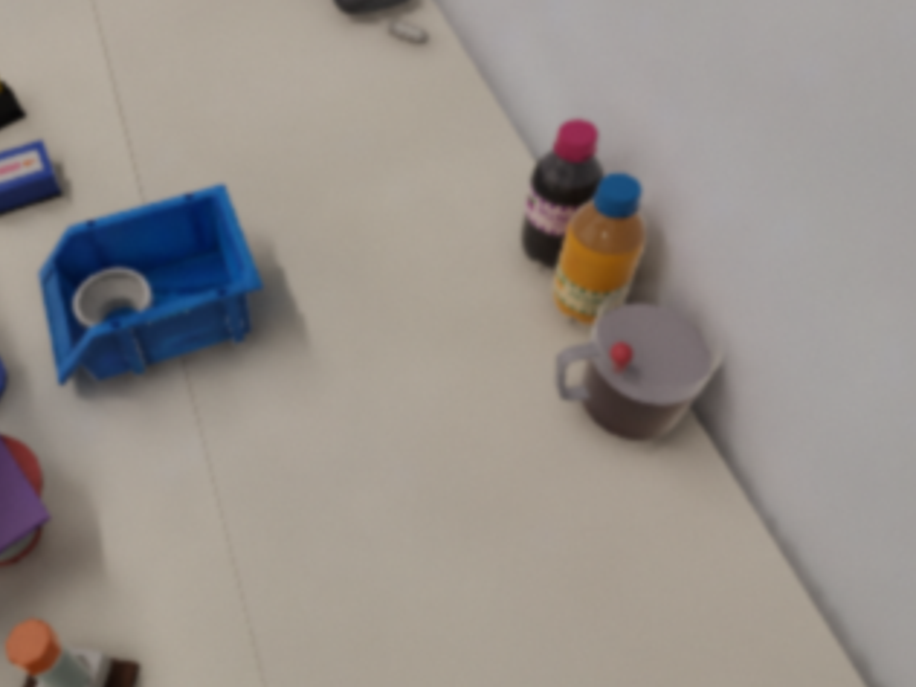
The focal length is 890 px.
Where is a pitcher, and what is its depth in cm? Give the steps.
Position in the image: (650, 395)
Endpoints: (592, 420), (689, 295)
Apparent size = sqrt((689 - 592)^2 + (420 - 295)^2) = 158 px
Real size ≈ 12.7 cm
Distance = focal length * real size / apparent size = 890 * 12.7 / 158 = 71.5 cm
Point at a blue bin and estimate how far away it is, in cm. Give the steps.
Position in the image: (184, 233)
Endpoints: (46, 316), (251, 258)
Apparent size = sqrt((251 - 46)^2 + (316 - 258)^2) = 213 px
Real size ≈ 18.5 cm
Distance = focal length * real size / apparent size = 890 * 18.5 / 213 = 77.3 cm
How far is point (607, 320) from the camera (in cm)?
71.6
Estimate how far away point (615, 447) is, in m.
0.725
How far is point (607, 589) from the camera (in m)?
0.653
